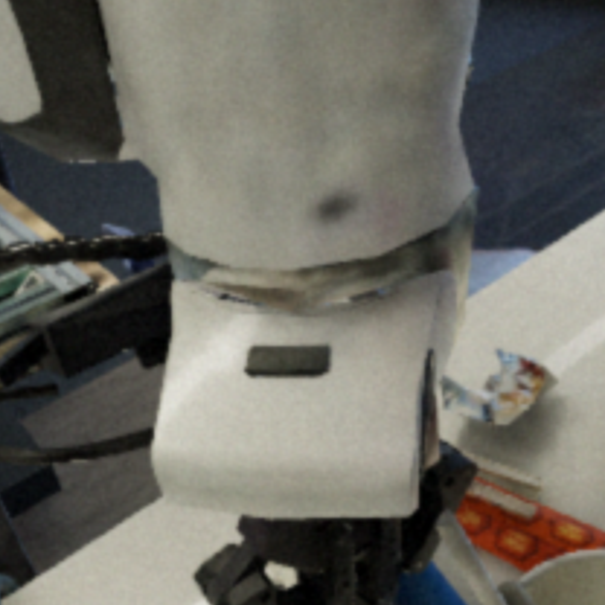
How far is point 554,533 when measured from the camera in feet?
1.250

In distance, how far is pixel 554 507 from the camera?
1.326ft

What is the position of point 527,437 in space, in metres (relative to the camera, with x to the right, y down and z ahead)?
(0.133, 0.086, 0.449)

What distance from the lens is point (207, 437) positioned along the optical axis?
16.5 cm

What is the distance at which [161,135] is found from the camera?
186 mm

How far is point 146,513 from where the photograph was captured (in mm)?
405

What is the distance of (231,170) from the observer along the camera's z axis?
174 mm

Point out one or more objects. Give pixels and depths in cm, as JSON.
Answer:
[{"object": "crumpled snack wrapper", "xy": [525, 385], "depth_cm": 44.4}]

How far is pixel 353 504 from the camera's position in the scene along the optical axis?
6.30 inches

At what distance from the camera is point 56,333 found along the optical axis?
0.831 ft
